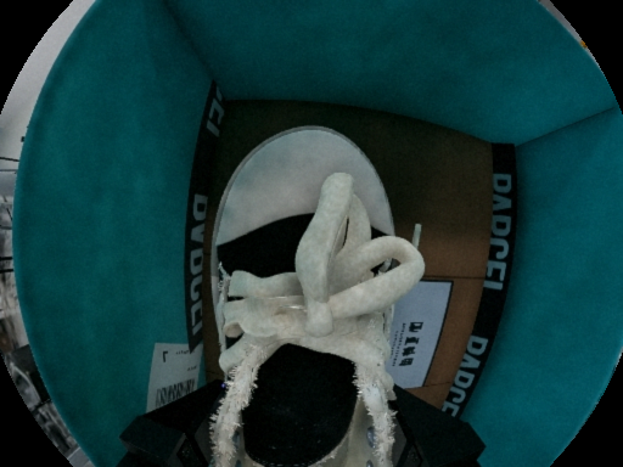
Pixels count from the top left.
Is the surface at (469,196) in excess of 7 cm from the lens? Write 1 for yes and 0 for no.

1

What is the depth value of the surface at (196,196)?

Close to 15.2 cm.

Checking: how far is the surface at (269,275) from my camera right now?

It's 8.4 cm away.

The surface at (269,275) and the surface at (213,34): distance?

13.5 cm

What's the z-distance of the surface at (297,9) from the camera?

7.3 cm, roughly.

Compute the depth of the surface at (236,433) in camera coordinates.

About 6.4 cm.

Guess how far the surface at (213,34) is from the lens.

About 8.8 cm from the camera.

